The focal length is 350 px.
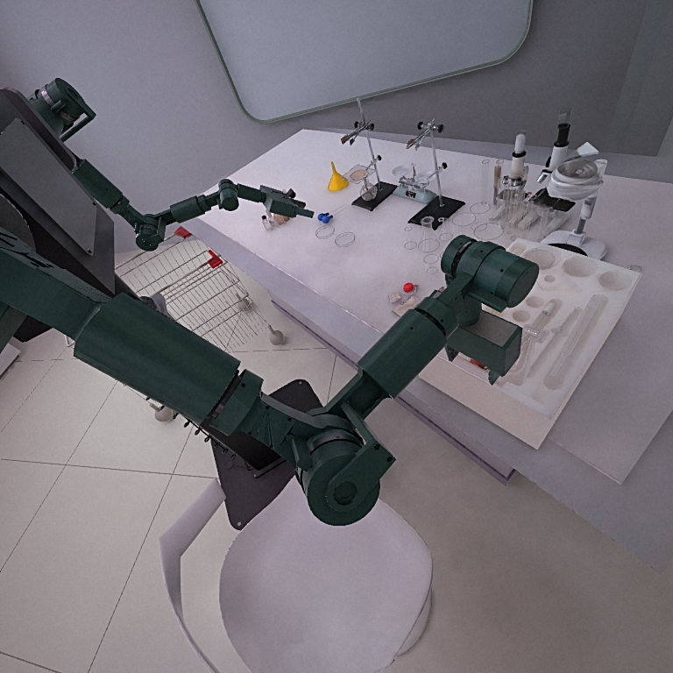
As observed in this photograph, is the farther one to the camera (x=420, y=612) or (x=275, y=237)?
(x=275, y=237)

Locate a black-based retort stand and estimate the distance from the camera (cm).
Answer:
(383, 187), 158.8 cm

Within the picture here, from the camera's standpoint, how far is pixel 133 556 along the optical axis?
1.627 metres

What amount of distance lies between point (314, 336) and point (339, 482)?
1.898 metres

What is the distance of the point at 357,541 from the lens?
2.521ft

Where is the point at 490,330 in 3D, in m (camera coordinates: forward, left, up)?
(0.507, -0.225, 0.008)

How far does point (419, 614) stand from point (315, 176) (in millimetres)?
1882

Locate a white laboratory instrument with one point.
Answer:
[584, 183]

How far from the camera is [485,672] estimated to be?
108.9 cm

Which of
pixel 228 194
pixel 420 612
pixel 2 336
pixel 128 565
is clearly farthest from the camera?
pixel 128 565

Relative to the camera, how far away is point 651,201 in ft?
3.635

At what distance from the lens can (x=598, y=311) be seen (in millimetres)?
764

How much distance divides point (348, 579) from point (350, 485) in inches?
23.39

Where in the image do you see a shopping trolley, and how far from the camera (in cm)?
(276, 338), 216.7 cm

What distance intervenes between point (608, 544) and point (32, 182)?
5.970 feet

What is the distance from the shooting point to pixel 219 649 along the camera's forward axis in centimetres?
131.3

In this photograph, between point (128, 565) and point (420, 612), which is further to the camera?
point (128, 565)

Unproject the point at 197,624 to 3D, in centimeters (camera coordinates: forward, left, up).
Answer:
(138.5, 55.6, -115.1)

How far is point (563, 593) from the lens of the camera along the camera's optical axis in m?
1.153

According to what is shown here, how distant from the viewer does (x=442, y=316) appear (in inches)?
14.88
